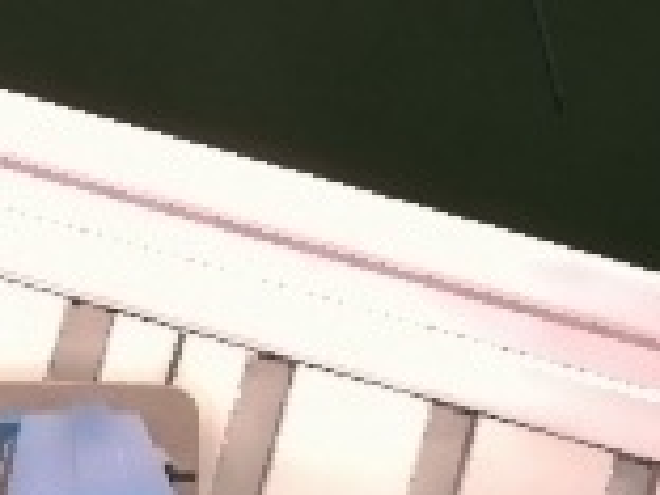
Tell me how far into the scene the surface at (129, 437) sits, measured from the camera. I need it in cm.
22.6cm.
what is distance of the surface at (129, 268) to the camera
I need it in cm.
33.6cm or so.
In terms of depth, which comes first from the camera: the surface at (133, 475) or the surface at (332, 116)?
I'd say the surface at (133, 475).
How far away from the viewer does the surface at (543, 103) sit, in cm?
It's roughly 119.1cm from the lens.
What's the spatial distance between the surface at (133, 475) and the surface at (129, 437), in cm?
~3.6cm
Distance between the surface at (349, 86) and the surface at (543, 103) please
I need it in cm.
About 14.2cm, straight-line.
So how far away from us is the surface at (349, 86) in this picture, in cm?
About 116.8cm.
What's the camera's distance to the surface at (404, 437), in cm?
34.4cm.
